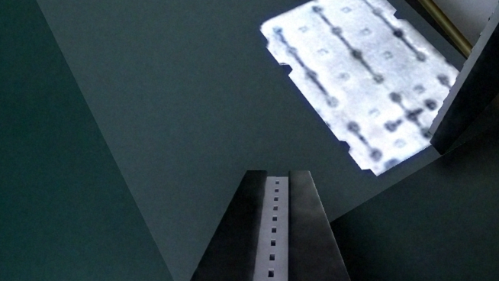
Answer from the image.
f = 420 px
[request] How distant is point (343, 132) from the gripper fingertips? Tell me briefly.
[reply] About 44 millimeters.
[request] How distant is point (414, 44) from the gripper fingertips? Tell me briefly.
[reply] About 86 millimeters.
[request] How distant is point (442, 56) from the gripper fingertips? Tell me briefly.
[reply] About 87 millimeters.
